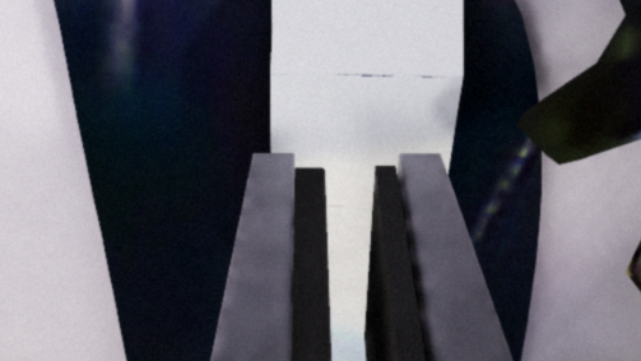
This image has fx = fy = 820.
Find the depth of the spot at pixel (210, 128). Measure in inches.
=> It's about 4.4 in away.
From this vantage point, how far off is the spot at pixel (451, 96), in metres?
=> I'd say 0.096 m.
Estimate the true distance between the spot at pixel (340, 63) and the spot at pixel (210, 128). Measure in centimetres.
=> About 2.6 cm, straight-line.
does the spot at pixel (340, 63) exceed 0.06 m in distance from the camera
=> Yep
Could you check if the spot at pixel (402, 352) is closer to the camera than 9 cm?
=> Yep
